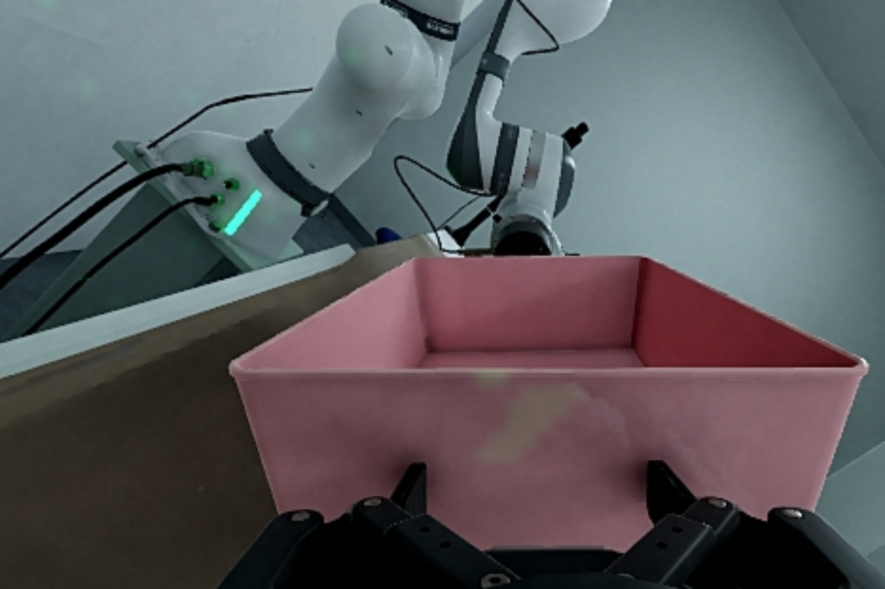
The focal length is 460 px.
Q: I need to point straight at pixel (x=209, y=563). How much left/right, how much up/down in cm? Tell me briefly.
A: It needs 16.2 cm left and 6.2 cm down.
Q: Identify the one nearer the gripper fingertips: pixel (x=160, y=476) or pixel (x=520, y=315). Tell me briefly.
A: Pixel (x=160, y=476) sits closer.
Q: How far is pixel (x=209, y=563) in front of your fingers, counting only the gripper's forward direction in cm? Tell me briefly.
A: Approximately 3.8 cm.
